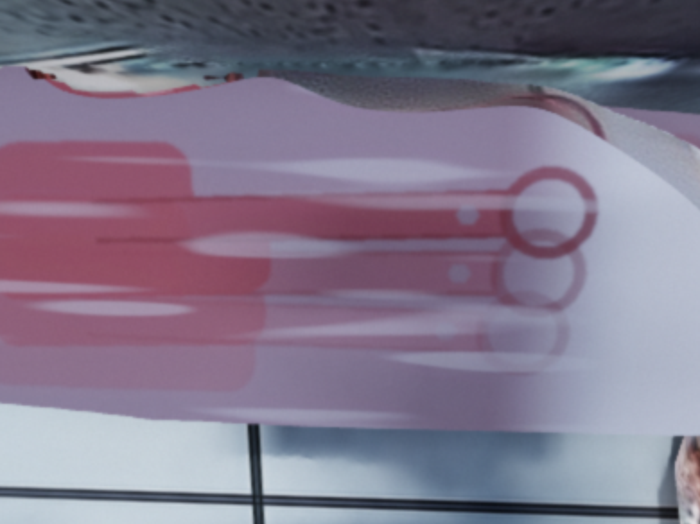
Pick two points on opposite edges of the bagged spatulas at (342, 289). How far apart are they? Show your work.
Physical size ≈ 12.6 cm
Edges: (339, 426), (349, 75)
Size in pixels = sqrt((349 - 339)^2 + (426 - 75)^2) = 351 px
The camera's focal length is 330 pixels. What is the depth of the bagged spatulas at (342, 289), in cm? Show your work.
Distance from the camera = focal length * physical size / size in pixels = 330 * 12.6 / 351 = 11.8 cm
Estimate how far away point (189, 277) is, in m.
0.12
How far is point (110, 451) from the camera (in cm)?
16.8
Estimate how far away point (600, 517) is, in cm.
16.8
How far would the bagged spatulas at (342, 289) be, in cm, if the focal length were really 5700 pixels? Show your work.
Distance from the camera = focal length * physical size / size in pixels = 5700 * 12.6 / 351 = 204.6 cm
